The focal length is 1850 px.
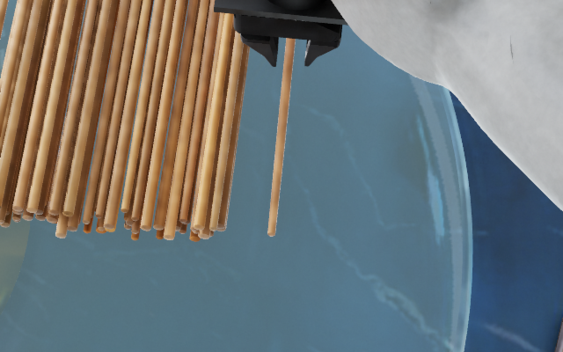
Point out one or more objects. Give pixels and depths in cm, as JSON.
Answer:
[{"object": "thin wooden rod", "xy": [151, 53], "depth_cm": 130.2}, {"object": "chopstick", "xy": [277, 179], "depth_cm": 127.3}]

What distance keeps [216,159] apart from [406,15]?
267 mm

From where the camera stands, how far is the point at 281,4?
1208mm

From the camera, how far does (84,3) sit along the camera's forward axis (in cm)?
134.3

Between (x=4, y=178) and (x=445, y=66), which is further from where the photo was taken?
(x=4, y=178)

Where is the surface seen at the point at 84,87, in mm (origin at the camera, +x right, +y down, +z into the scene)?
(-137, -61, 1287)

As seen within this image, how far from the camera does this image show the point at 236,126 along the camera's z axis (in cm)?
127.5

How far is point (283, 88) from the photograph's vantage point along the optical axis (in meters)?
1.309

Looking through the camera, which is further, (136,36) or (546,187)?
(136,36)

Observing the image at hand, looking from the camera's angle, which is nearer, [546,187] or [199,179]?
[546,187]

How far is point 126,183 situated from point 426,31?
30.1 cm

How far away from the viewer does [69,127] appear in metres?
1.262

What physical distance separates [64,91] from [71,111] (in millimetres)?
23

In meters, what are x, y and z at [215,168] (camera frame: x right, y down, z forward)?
(-0.045, -0.005, 1.257)

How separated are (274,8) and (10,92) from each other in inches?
8.03

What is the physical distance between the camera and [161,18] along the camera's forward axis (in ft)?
4.330

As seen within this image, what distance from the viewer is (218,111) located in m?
1.272

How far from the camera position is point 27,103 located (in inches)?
50.43
